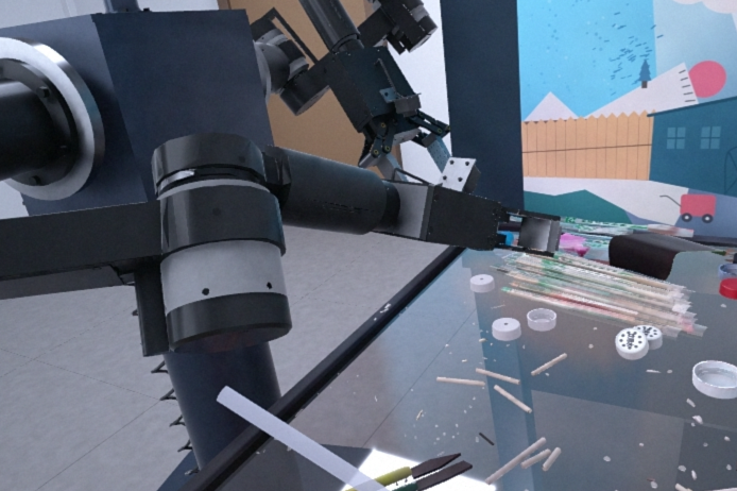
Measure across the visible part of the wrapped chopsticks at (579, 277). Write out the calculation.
Real span ≈ 22.4 cm
Edge pixels: (505, 258), (682, 304)
Span in pixels = √((682 − 505)² + (304 − 258)²) = 183 px
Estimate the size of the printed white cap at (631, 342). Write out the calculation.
Real span ≈ 3.0 cm
Edge pixels: (631, 328), (631, 360)
Span in pixels = 360 − 328 = 32 px
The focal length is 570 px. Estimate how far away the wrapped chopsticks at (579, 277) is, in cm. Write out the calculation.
Distance from the camera = focal length × real span ÷ span in pixels = 570 × 22.4 ÷ 183 = 69.8 cm
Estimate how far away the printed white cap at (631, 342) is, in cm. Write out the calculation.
Distance from the camera = focal length × real span ÷ span in pixels = 570 × 3.0 ÷ 32 = 53.4 cm
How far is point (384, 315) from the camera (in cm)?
66.2
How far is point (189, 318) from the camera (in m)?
0.261
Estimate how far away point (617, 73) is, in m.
0.758
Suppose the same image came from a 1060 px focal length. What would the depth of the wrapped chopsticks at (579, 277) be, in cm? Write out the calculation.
Distance from the camera = focal length × real span ÷ span in pixels = 1060 × 22.4 ÷ 183 = 129.7 cm
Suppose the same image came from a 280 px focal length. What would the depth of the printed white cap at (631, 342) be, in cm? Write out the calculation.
Distance from the camera = focal length × real span ÷ span in pixels = 280 × 3.0 ÷ 32 = 26.2 cm
